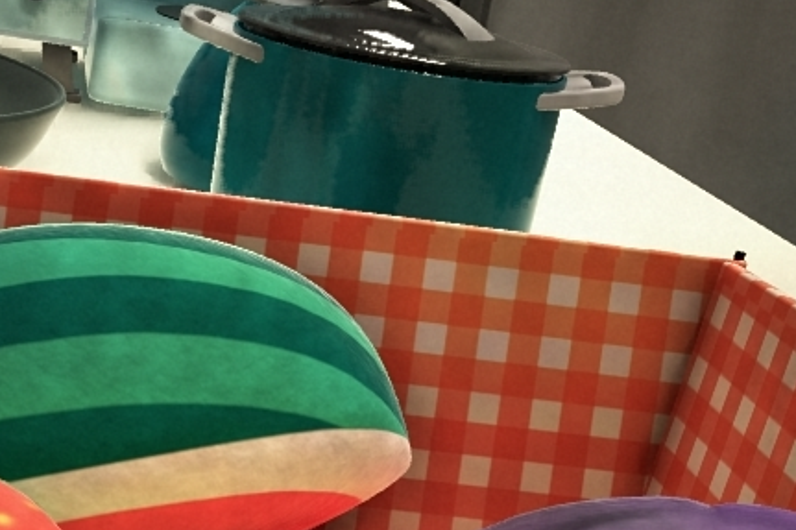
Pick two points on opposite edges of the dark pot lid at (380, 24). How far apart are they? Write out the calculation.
Real size ~ 10.1 cm
Endpoints: (264, 5), (555, 53)
Size in the image = sqrt((555 - 264)**2 + (53 - 5)**2) = 295 px
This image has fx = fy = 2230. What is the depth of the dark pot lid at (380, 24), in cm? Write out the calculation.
Distance = focal length * real size / size in the image = 2230 * 10.1 / 295 = 76.3 cm
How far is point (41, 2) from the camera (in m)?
1.02
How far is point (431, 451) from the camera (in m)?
0.37
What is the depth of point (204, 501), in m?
0.32
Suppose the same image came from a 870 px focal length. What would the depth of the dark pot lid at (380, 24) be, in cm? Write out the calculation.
Distance = focal length * real size / size in the image = 870 * 10.1 / 295 = 29.8 cm
